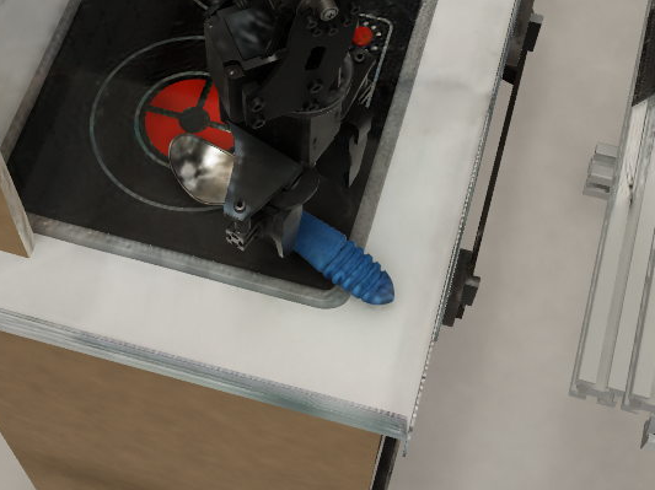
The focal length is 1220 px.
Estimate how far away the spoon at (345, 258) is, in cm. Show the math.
Actual span ≈ 2.2 cm
Edges: (330, 278), (356, 244)
Span in pixels = √((356 - 330)² + (278 - 244)²) = 43 px
Depth = focal length × actual span / span in pixels = 1220 × 2.2 / 43 = 62.4 cm
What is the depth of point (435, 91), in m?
0.642
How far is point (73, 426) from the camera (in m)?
0.789
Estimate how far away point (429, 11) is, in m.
0.661
